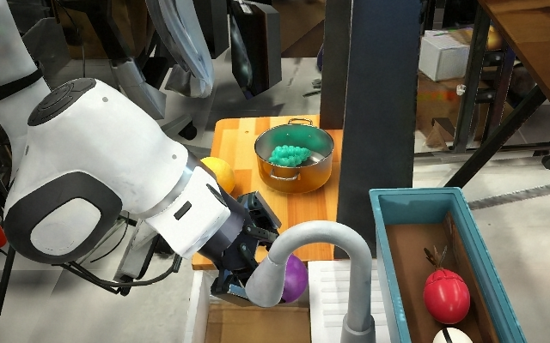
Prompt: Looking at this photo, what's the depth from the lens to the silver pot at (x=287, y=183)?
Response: 856mm

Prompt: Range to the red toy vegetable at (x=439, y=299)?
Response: 496mm

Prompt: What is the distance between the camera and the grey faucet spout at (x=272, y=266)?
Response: 517mm

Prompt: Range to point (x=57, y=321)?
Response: 1419mm

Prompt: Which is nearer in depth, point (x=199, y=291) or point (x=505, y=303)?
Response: point (x=505, y=303)

